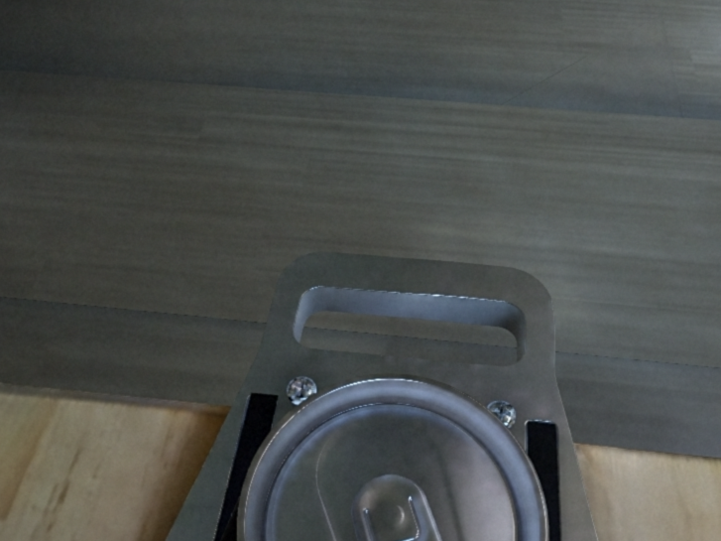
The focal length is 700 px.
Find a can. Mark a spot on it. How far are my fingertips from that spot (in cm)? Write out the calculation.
Where the fingertips would meet: pixel (384, 527), depth ≈ 16.4 cm
Can: pixel (381, 458), depth ≈ 12.3 cm
Forward = object depth - fingertip depth = 12.3 - 16.4 = -4.1 cm
Right of the fingertips ≈ -0.1 cm
Down from the fingertips ≈ -2.7 cm
Distance = sqrt(forward^2 + right^2 + down^2) = sqrt((-4.1)^2 + (-0.1)^2 + (-2.7)^2) = 4.9 cm
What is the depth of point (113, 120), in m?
1.514
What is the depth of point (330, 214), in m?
1.344
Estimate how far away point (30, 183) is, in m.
1.406
